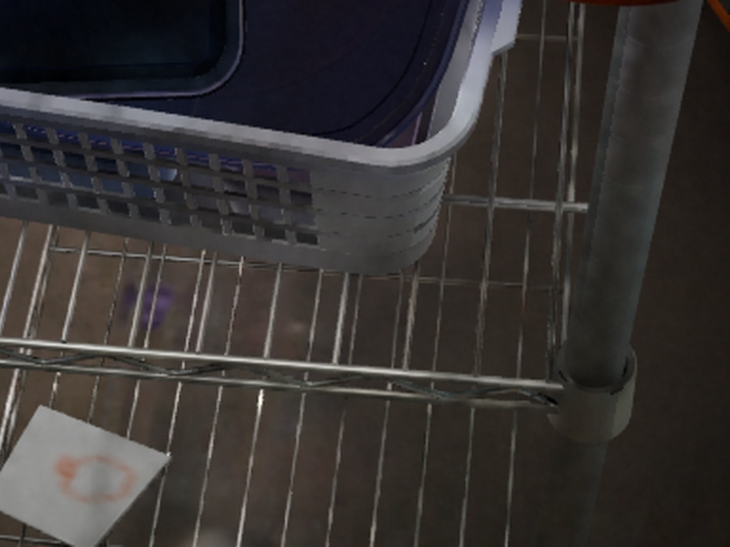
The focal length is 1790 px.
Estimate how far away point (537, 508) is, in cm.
148.1
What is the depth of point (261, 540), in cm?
148.0
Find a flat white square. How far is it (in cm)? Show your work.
Location: (76, 479)
Opposite edges: (14, 448), (131, 506)
Size in pixels = sqrt((131 - 14)^2 + (506 - 448)^2) = 131 px
True size ≈ 9.6 cm
Distance from the camera = focal length * true size / size in pixels = 1790 * 9.6 / 131 = 131.2 cm
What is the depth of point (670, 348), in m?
1.558
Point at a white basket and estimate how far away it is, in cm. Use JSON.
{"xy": [352, 202], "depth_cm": 74.1}
